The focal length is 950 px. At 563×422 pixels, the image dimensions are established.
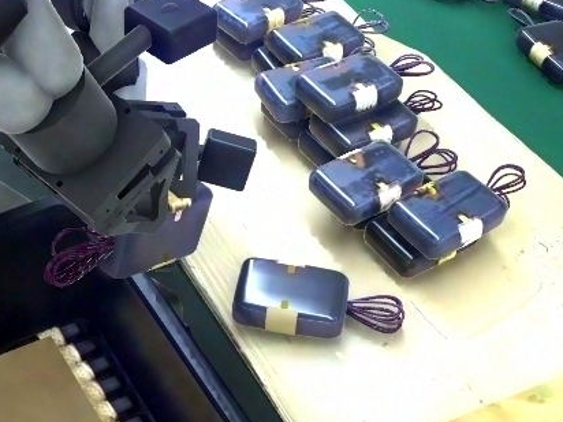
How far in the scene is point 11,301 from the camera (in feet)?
3.12

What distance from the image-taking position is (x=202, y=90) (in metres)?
0.95

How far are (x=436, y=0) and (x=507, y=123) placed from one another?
0.737 feet

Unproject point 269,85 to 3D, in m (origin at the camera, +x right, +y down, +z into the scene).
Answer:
(-0.011, -0.117, 0.885)

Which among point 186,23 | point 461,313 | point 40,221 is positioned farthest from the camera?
point 40,221

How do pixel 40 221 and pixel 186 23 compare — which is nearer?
pixel 186 23

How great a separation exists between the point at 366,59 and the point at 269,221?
0.18 m

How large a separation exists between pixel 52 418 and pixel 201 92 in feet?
1.15

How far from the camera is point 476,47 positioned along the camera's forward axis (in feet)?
3.48

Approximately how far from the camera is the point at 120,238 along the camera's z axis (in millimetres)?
625

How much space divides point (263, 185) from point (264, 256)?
86mm

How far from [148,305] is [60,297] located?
0.20 meters

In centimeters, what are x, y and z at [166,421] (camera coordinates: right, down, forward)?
(-11.0, 20.0, 90.3)

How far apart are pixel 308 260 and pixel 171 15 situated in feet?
1.01

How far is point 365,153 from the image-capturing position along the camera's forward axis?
0.82 meters

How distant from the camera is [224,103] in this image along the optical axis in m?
0.94

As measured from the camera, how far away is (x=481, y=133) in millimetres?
931

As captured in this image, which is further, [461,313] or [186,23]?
[461,313]

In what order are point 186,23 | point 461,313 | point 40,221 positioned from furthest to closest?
point 40,221 > point 461,313 > point 186,23

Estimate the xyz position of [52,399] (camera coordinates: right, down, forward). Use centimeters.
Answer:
(-22.1, 18.3, 91.2)

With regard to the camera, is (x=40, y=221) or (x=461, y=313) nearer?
(x=461, y=313)

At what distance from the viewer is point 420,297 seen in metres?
0.78

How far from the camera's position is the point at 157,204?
0.60 meters
